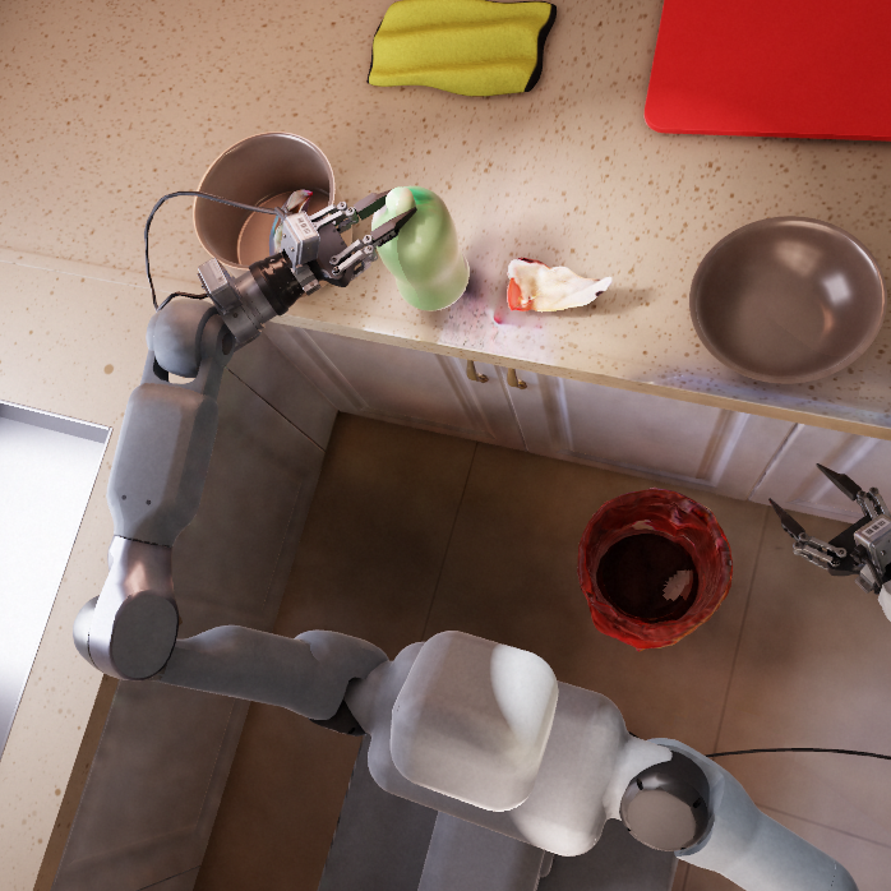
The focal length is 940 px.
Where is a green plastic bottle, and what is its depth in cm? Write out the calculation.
Position in the image: (412, 254)
Endpoints: (385, 265), (456, 229)
Apparent span = sqrt((456 - 385)^2 + (265 - 229)^2) = 80 px
Physical span ≈ 9.6 cm
Depth = focal length * physical span / apparent span = 940 * 9.6 / 80 = 112.8 cm
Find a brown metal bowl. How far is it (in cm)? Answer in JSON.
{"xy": [741, 309], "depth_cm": 117.8}
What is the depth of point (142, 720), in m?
1.541
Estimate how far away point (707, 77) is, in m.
1.251
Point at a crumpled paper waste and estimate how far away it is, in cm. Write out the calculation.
Position in the image: (543, 287)
Endpoints: (509, 284), (610, 284)
Apparent span = 610 - 509 = 101 px
Physical span ≈ 13.5 cm
Depth = focal length * physical span / apparent span = 940 * 13.5 / 101 = 125.6 cm
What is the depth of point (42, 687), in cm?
134.6
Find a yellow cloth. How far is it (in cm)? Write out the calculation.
Position in the image: (443, 59)
Endpoints: (374, 38), (543, 51)
Apparent span = sqrt((543 - 374)^2 + (51 - 38)^2) = 169 px
Physical span ≈ 25.2 cm
Depth = focal length * physical span / apparent span = 940 * 25.2 / 169 = 140.2 cm
